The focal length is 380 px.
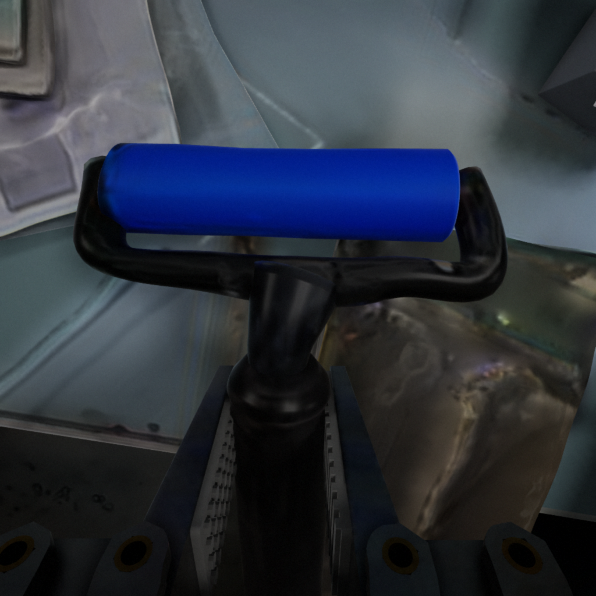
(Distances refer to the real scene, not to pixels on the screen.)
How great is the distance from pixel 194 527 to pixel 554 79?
234 millimetres

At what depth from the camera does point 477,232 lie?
0.336 ft

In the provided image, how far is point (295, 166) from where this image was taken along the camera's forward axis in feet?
0.340

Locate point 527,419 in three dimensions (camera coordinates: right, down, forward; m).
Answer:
(0.105, 0.056, 0.173)

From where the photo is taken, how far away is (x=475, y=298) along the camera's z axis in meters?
0.102

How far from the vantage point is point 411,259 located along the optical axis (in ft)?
0.331

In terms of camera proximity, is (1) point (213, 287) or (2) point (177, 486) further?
(1) point (213, 287)

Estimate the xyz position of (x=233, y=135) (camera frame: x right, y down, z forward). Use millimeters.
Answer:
(-33, -83, 194)

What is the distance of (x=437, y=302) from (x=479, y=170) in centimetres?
7.0

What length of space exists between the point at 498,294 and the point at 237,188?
126mm

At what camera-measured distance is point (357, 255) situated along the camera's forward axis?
15.9 centimetres

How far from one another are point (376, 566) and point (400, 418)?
0.119 meters

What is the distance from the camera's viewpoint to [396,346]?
0.168 m

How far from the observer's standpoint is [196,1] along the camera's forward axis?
178 mm

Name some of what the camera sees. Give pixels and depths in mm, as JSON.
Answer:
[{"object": "hand roller", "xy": [285, 410], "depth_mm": 95}]

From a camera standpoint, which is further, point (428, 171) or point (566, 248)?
point (566, 248)

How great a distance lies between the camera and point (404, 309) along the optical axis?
165mm
